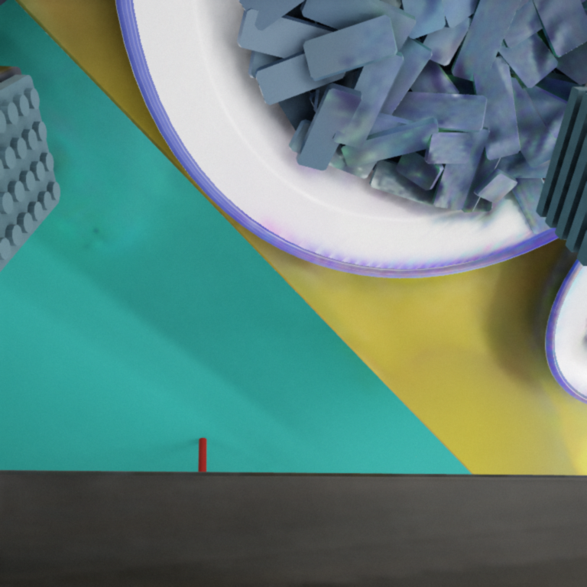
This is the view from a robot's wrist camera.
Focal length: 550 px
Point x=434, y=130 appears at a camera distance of 18.8 cm.
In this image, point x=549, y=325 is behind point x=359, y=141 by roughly 8.4 cm.
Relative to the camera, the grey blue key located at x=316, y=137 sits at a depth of 18.9 cm.
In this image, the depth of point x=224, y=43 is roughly 17.7 cm.
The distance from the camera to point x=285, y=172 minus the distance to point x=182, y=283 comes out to -102.0 cm.
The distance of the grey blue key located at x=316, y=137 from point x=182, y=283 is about 106.9 cm.
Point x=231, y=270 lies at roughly 121.9 cm from the camera.
